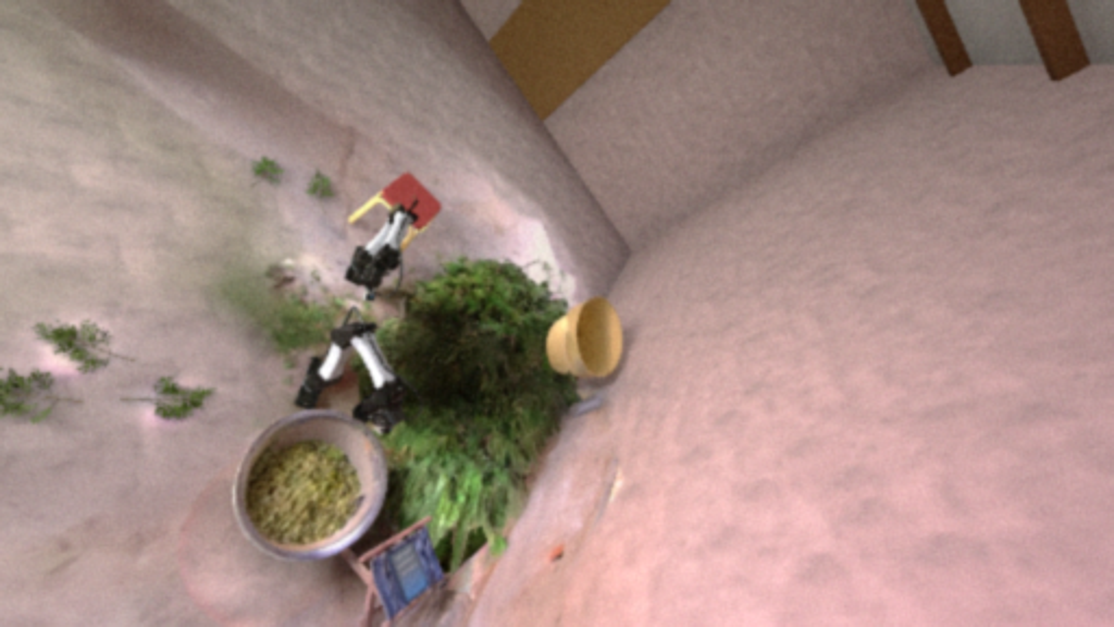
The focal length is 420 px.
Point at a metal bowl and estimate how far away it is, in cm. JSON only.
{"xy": [353, 436], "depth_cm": 158.0}
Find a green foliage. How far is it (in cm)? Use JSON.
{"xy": [538, 325], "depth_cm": 236.9}
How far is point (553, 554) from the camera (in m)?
1.430
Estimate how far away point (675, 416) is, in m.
1.628
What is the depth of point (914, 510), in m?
0.843
